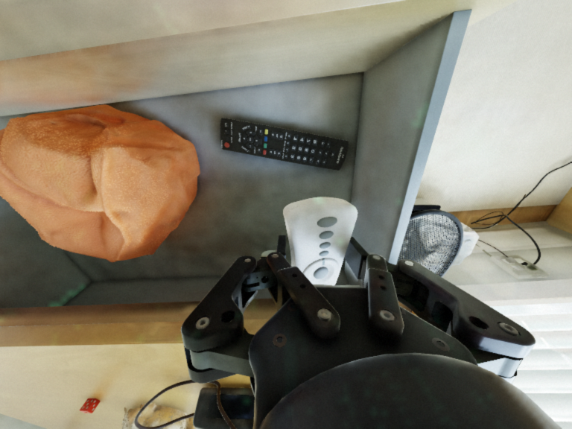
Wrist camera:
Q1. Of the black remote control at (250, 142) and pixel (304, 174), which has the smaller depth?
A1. The black remote control at (250, 142) sits closer.

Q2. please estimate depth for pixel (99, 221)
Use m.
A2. Depth: 0.244 m.

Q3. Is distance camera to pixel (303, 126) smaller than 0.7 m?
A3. Yes

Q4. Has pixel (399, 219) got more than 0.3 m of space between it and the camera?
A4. No

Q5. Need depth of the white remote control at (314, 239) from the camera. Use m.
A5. Approximately 0.136 m.

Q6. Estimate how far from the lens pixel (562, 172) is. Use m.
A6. Estimated at 0.812 m.

